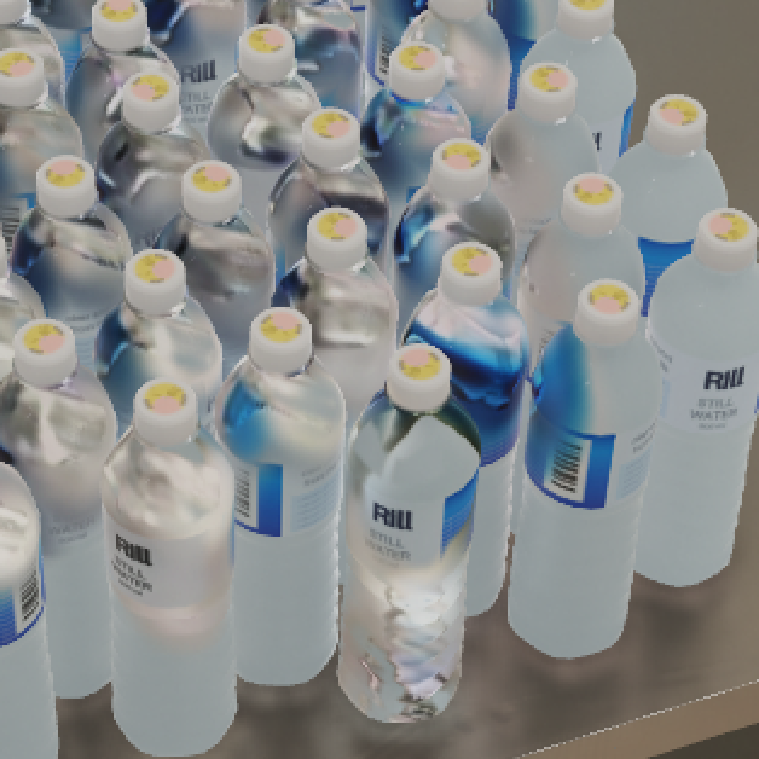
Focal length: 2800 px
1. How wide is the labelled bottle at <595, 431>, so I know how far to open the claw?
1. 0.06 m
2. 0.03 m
1
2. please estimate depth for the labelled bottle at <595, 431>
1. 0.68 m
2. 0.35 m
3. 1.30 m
3
